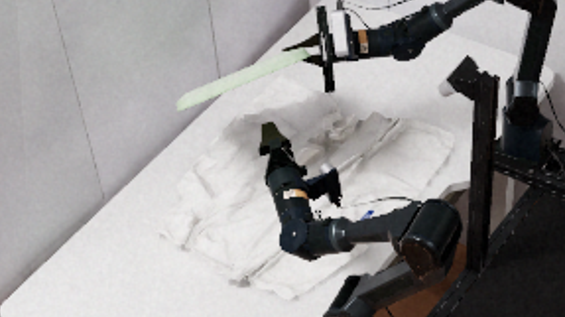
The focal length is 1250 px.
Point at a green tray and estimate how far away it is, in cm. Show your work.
Pixel: (288, 58)
Edge pixels: (177, 104), (306, 50)
Apparent size = √((306 − 177)² + (104 − 50)²) = 140 px
Real size ≈ 24.9 cm
Distance = focal length × real size ÷ apparent size = 1250 × 24.9 ÷ 140 = 222.3 cm
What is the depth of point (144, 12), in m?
2.487
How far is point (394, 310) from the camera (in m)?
3.263
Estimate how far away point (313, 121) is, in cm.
269.6
